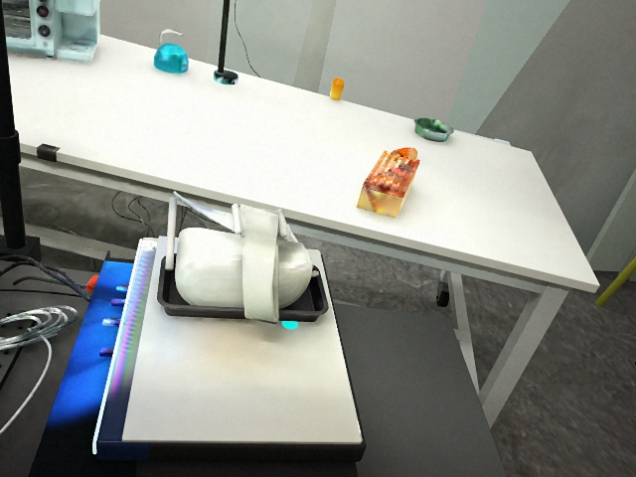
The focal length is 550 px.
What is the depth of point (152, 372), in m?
0.663
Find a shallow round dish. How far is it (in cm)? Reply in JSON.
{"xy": [430, 125], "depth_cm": 191.4}
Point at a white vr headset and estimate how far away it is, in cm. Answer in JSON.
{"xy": [201, 266], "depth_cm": 71.8}
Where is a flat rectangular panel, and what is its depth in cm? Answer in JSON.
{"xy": [292, 371], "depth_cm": 70.9}
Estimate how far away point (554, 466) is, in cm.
179.8
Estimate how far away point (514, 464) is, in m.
1.772
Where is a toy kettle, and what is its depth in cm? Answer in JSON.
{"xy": [178, 62], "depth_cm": 184.0}
